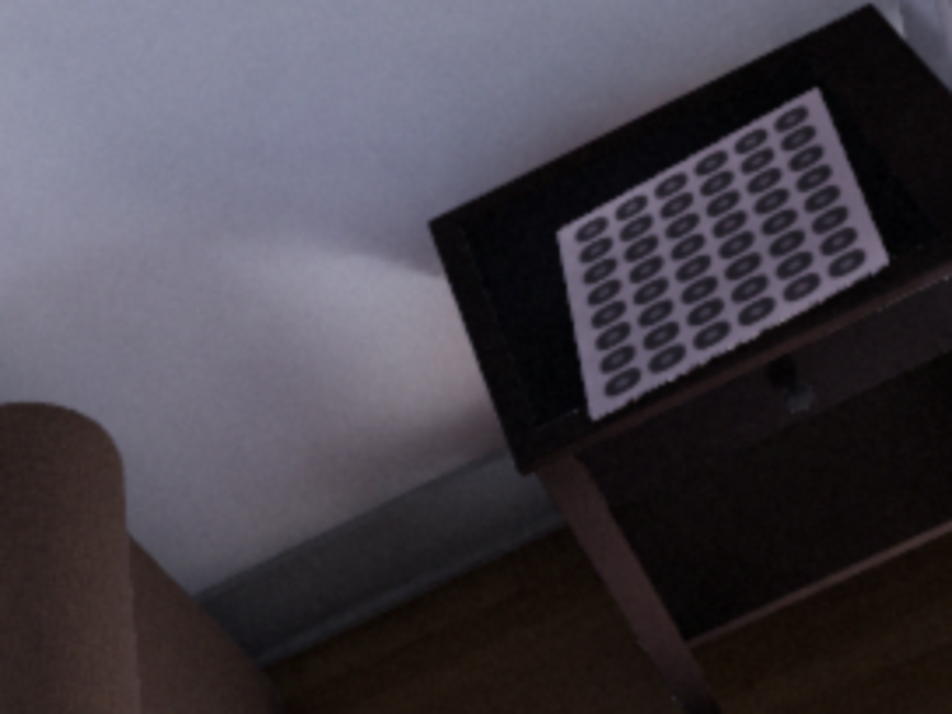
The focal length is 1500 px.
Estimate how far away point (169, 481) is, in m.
1.97
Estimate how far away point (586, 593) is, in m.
2.08
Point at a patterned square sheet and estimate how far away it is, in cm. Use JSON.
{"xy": [666, 299], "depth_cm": 150.7}
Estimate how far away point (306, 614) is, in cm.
218.2
